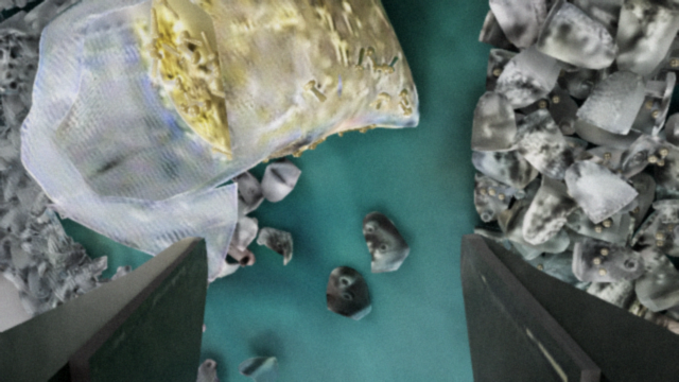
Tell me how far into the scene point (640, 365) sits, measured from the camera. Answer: In camera coordinates, point (640, 365) has a depth of 7.7 centimetres.
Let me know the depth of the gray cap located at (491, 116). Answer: From the lens, the gray cap located at (491, 116) is about 22.3 centimetres away.
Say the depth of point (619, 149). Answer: In this image, the depth of point (619, 149) is roughly 22.4 centimetres.
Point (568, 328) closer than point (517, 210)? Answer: Yes.
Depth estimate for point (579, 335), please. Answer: Relative to the camera, point (579, 335) sits at a depth of 8.5 centimetres.
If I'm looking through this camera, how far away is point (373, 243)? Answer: The distance between the camera and point (373, 243) comes out to 30.9 centimetres.
